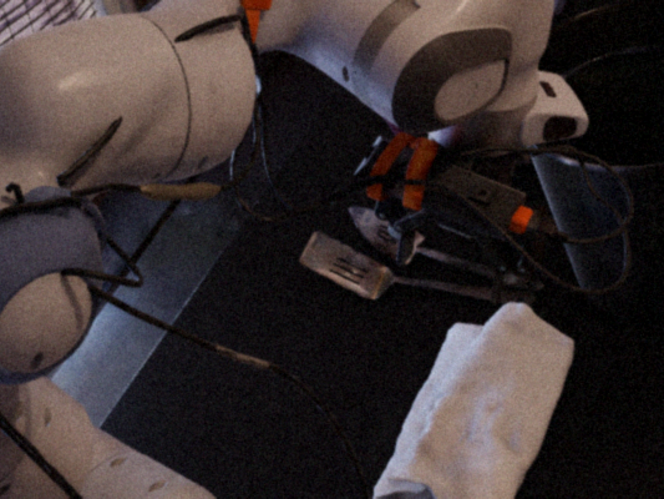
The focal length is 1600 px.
Input: For this image, determine the depth of the metal spatula located at 314,253. Tell me briefly.
Output: Somewhere near 1.88 m.
Input: Give me the depth of the spot at 247,11. Tell me briefly.
Output: 1.16 m, roughly.
Input: What distance is the folded white towel located at 490,407 from the camera at? Tell me briefly.
Output: 1.64 m, roughly.
Input: How far away does the spot at 314,307 sit from the point where this was shot? Tell me briefly.
Output: Its depth is about 1.88 m.
Input: Of the spot at 35,487 and the spot at 516,290, which sits deeper in the scene? Tell me briefly.
Output: The spot at 516,290 is the farther one.
Input: The metal spatula located at 314,253 from the folded white towel located at 490,407, distance? Tell me briefly.
Output: Around 0.33 m.
